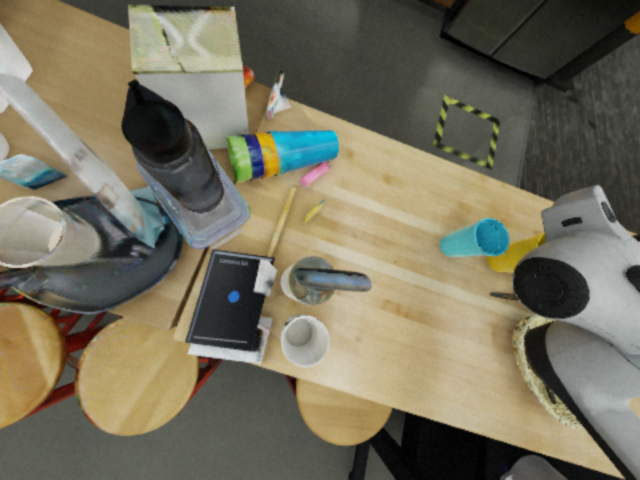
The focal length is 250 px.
I want to know how far the dark water bottle at (196,186) is from the camera. Report lengths in m.
=> About 0.348 meters from the camera.
From where this photo was taken, how far away is the off-white cup at (32,220)? Report lengths in m.
=> The camera is 0.395 meters from the off-white cup at (32,220).
How much more distant from the viewpoint is pixel (258,408) than pixel (126,371)? Report lengths in m.
=> Looks like 0.746 meters.
Camera-to-pixel (219,139) range? Report lengths in m.
=> The depth is 0.516 meters.
Give me the range from the camera to pixel (95,279). Report lengths in m.
=> I'd say 0.446 meters.
Estimate depth: pixel (55,326). Report lengths in m.
=> I'd say 0.569 meters.
Range to pixel (120,403)? Report lengths in m.
=> That's 0.569 meters.
